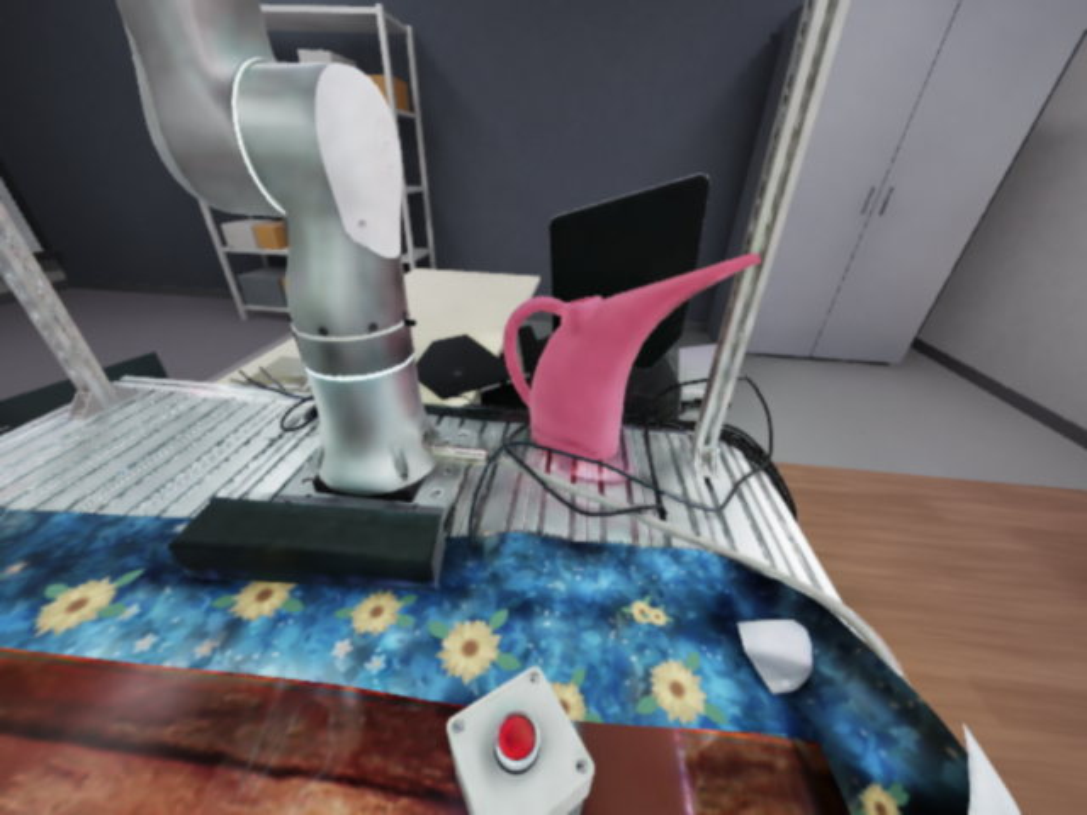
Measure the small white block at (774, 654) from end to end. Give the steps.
Real size ≈ 6.0 cm
Opposite edges: (752, 661), (811, 643)
Size in pixels = √((811 - 752)² + (661 - 643)²) = 62 px
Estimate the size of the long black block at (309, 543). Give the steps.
Real size ≈ 27.7 cm
Opposite edges: (176, 535), (443, 552)
Size in pixels = √((443 - 176)² + (552 - 535)²) = 268 px
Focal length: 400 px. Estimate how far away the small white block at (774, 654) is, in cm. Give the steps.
Distance from the camera = focal length · real size / size in pixels = 400 · 6.0 / 62 = 38.7 cm
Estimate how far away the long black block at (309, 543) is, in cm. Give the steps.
Distance from the camera = focal length · real size / size in pixels = 400 · 27.7 / 268 = 41.3 cm
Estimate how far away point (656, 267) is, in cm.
85.5
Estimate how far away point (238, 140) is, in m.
0.324
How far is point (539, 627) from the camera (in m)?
0.405
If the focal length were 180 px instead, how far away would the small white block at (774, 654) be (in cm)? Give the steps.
Distance from the camera = focal length · real size / size in pixels = 180 · 6.0 / 62 = 17.4 cm
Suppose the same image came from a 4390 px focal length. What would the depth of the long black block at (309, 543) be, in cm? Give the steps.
Distance from the camera = focal length · real size / size in pixels = 4390 · 27.7 / 268 = 453.7 cm
